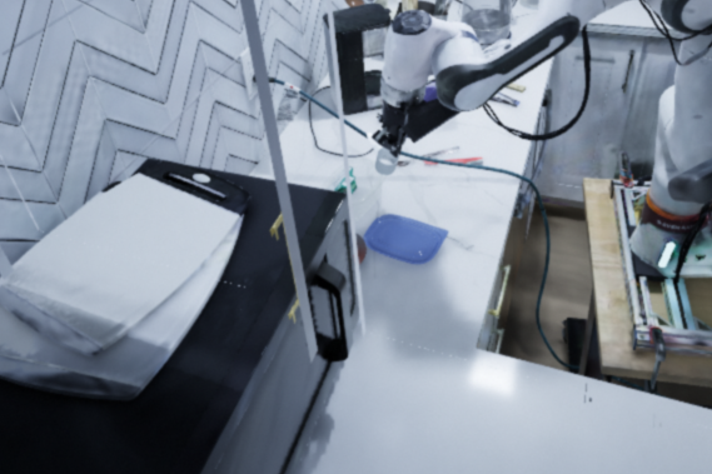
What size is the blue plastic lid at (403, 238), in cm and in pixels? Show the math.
Actual span ≈ 16.1 cm
Edge pixels: (368, 227), (438, 250)
Apparent span = √((438 - 368)² + (250 - 227)²) = 74 px
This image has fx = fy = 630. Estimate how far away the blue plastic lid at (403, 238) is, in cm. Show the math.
Depth = focal length × actual span / apparent span = 630 × 16.1 / 74 = 137.1 cm
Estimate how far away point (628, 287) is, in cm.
139.1
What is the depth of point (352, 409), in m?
1.041
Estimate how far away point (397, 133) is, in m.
1.286
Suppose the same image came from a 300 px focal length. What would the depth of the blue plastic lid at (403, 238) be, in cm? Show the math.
Depth = focal length × actual span / apparent span = 300 × 16.1 / 74 = 65.3 cm
